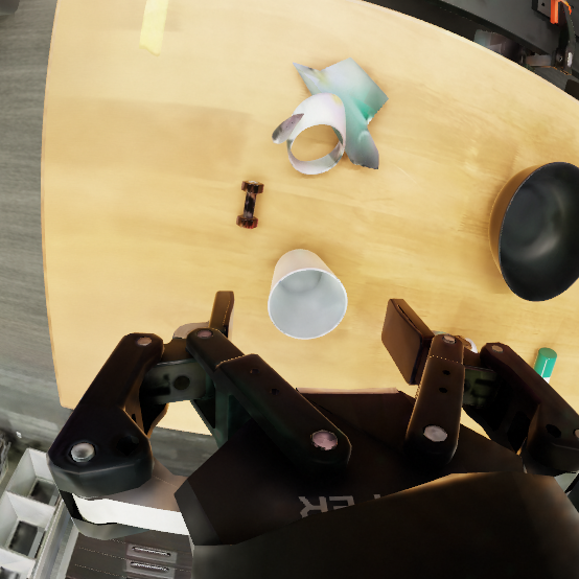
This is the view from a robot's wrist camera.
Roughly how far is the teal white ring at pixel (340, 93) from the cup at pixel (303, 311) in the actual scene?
The teal white ring at pixel (340, 93) and the cup at pixel (303, 311) are 23.2 cm apart.
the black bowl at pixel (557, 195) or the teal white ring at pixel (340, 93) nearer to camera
Weighing the black bowl at pixel (557, 195) against the teal white ring at pixel (340, 93) for camera distance, the nearer is the teal white ring.
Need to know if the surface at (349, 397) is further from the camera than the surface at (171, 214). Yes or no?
no
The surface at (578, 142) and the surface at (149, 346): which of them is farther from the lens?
Between the surface at (578, 142) and the surface at (149, 346), the one lying at greater depth is the surface at (578, 142).
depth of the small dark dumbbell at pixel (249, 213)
The distance from the camera to the small dark dumbbell at pixel (249, 213) comes out to 39.0 cm.
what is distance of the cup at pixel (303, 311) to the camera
Along the camera's viewing axis, the cup at pixel (303, 311) is 41.8 cm out.
